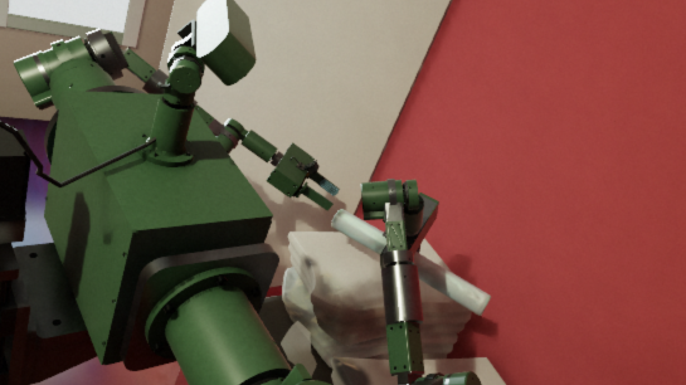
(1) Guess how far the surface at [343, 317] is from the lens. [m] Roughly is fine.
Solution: ~1.2 meters.
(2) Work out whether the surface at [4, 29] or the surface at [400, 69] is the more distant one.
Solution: The surface at [4, 29].
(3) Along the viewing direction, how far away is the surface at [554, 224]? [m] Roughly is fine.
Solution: ~1.2 meters.
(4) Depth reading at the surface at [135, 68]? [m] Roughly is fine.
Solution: ~1.4 meters.
